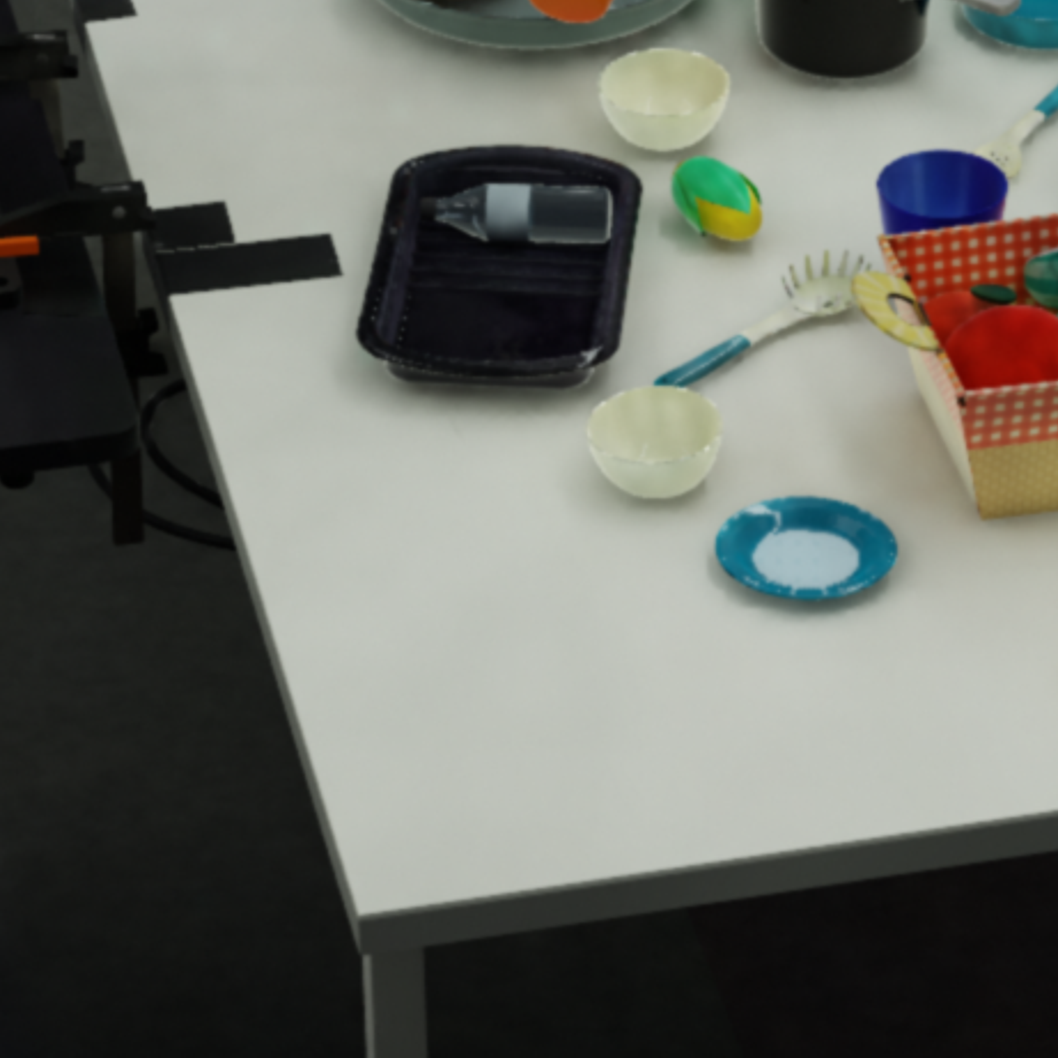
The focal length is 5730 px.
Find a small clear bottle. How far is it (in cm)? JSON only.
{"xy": [492, 221], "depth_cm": 347.0}
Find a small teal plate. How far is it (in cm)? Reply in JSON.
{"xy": [760, 558], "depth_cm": 320.8}
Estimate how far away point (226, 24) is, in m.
3.720
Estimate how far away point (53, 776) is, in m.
4.335
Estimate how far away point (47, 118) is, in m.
3.619
